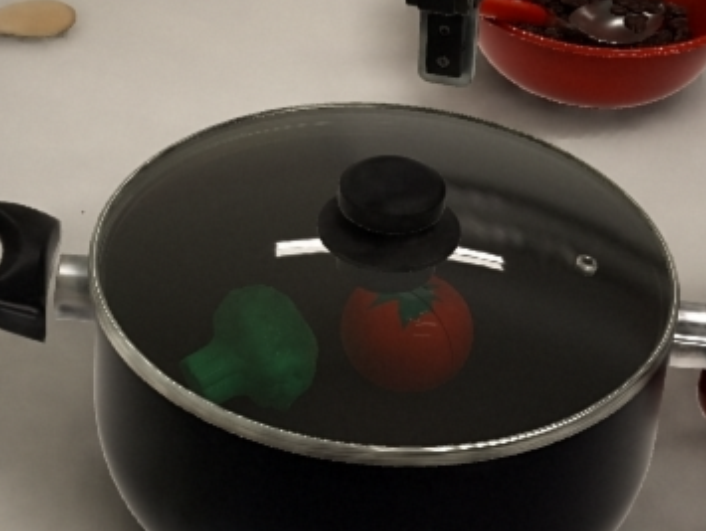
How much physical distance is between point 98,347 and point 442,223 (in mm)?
152

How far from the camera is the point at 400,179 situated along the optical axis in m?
1.584

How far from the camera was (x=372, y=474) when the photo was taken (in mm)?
1525

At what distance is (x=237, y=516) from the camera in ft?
5.107

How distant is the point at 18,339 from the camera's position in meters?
1.747

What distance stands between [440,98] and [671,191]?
13.2cm

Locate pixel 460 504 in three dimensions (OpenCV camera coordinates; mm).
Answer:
(43, 95, 1539)

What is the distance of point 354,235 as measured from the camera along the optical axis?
1.587m

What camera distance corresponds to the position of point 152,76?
1928 mm

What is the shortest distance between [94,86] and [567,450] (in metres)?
0.457

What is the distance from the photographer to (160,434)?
1.565m

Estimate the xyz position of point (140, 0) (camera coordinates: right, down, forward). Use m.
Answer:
(-0.109, -0.136, 1.984)

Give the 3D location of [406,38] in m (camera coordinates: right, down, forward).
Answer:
(0.027, -0.115, 1.971)

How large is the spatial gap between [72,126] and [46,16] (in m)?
0.094

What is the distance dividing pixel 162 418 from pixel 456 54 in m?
0.194

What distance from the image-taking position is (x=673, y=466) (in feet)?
5.589

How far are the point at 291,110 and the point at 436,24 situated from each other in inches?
8.60

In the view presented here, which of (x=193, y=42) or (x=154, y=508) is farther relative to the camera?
(x=193, y=42)

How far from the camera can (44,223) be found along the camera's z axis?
5.364ft
